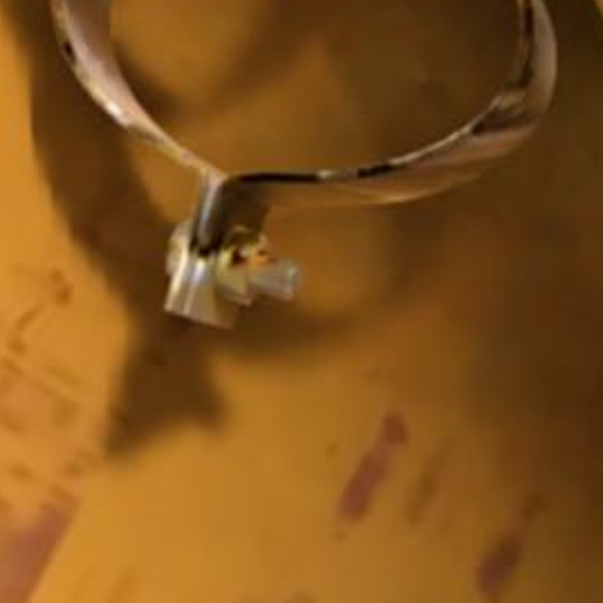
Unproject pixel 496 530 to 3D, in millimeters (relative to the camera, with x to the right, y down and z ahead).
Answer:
(36, 42, 288)

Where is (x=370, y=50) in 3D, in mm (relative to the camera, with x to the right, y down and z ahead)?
(12, -43, 274)

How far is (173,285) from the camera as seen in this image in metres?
0.237

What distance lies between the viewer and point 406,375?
28.2 cm

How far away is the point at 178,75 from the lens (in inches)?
10.73

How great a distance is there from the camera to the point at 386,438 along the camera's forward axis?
0.284 m

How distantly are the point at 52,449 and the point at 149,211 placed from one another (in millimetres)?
46

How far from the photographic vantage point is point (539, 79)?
23.2 cm

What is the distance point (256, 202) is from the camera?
0.812 feet

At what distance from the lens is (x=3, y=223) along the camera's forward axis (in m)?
0.275

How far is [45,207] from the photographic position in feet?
0.901

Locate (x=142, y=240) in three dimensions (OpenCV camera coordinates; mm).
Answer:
(-28, -10, 276)

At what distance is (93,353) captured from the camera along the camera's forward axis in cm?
27.9
